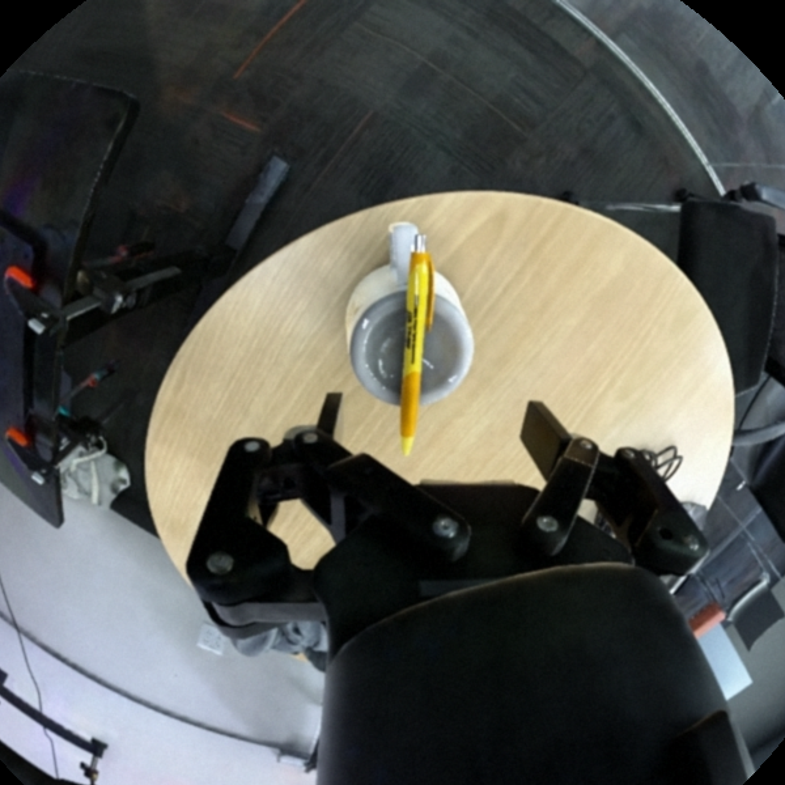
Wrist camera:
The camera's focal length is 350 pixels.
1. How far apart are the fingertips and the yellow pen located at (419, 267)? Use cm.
7.1 centimetres
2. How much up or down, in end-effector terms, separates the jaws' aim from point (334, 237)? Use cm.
up by 8.0 centimetres
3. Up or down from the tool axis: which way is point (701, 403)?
down
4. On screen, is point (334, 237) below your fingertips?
no
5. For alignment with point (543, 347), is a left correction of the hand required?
no
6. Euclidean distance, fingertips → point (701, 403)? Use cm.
41.5 centimetres
